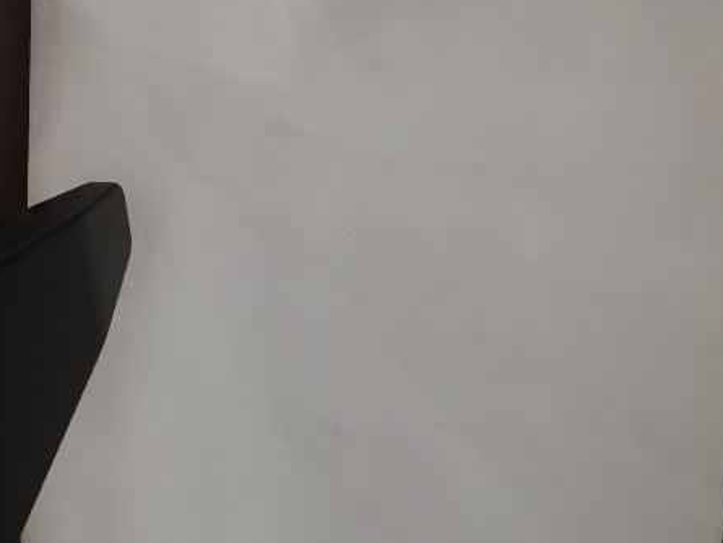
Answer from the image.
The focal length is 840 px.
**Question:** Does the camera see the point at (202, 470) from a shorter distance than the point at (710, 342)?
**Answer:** No

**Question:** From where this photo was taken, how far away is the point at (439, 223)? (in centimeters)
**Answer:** 11.0 centimetres

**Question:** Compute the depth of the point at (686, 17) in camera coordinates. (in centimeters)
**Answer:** 9.0 centimetres

